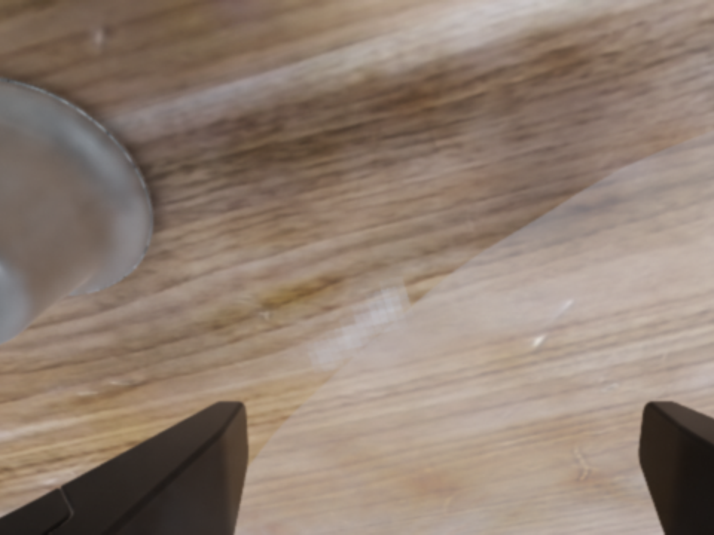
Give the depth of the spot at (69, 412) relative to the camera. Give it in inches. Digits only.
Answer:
11.2
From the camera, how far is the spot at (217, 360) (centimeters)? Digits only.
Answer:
26.2
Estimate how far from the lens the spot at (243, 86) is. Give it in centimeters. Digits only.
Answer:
19.8
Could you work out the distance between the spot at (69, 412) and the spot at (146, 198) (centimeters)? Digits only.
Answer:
11.2
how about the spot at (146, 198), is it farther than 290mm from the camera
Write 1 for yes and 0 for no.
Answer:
0
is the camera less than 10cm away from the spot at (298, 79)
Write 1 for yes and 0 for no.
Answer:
0
